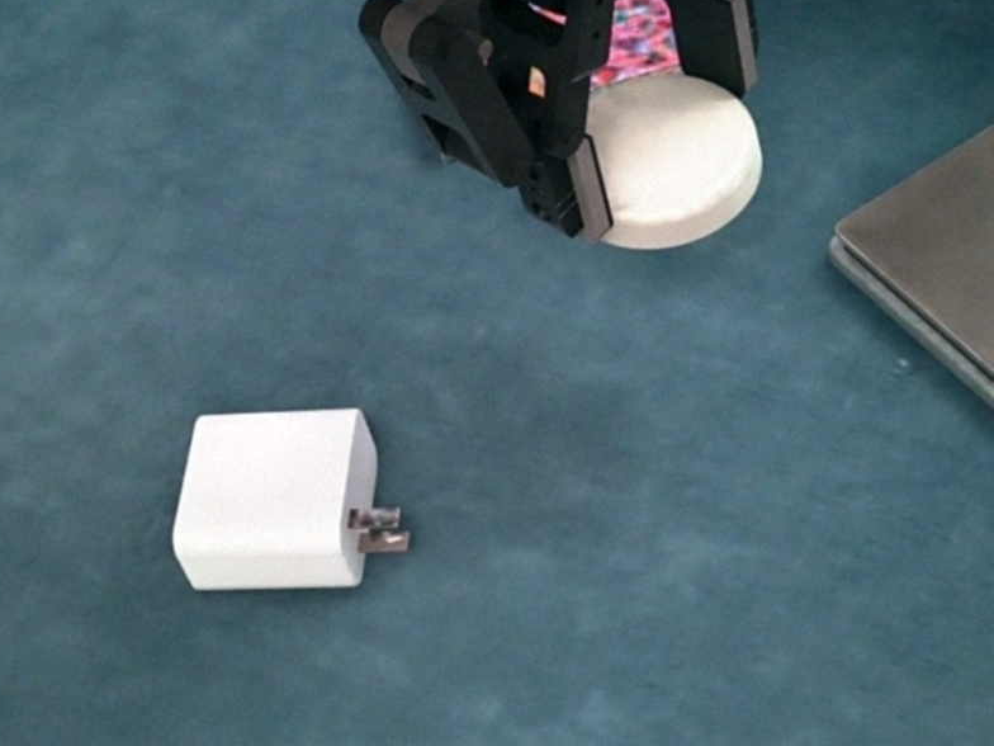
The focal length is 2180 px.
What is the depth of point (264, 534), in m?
0.631
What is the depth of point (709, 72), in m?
0.594
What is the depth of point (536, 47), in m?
0.527
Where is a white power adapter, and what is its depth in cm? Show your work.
Position in the image: (301, 466)
Edge pixels: (178, 505), (372, 496)
Size in pixels = √((372 - 178)² + (505 - 496)²) = 194 px
Actual size ≈ 5.9 cm
Distance from the camera = focal length × actual size / size in pixels = 2180 × 5.9 / 194 = 66.3 cm
